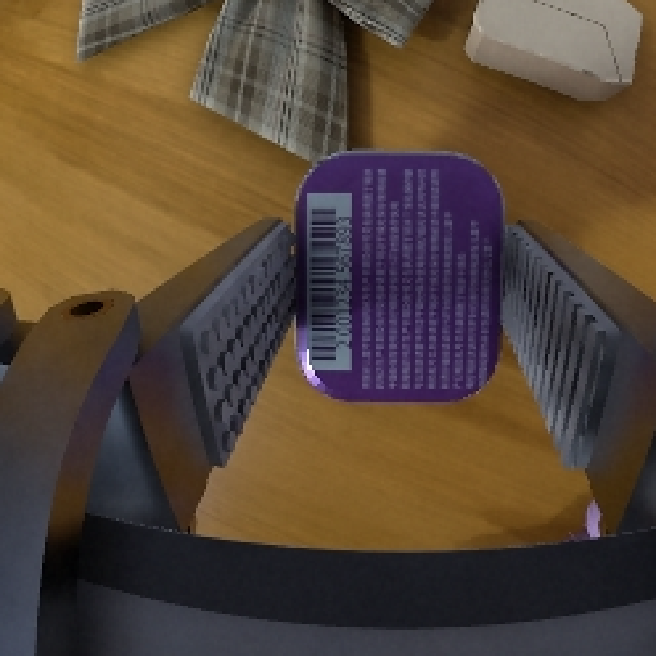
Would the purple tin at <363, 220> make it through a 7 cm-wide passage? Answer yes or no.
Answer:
yes
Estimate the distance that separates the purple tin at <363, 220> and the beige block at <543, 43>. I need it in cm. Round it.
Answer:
9
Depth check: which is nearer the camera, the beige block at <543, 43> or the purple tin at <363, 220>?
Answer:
purple tin
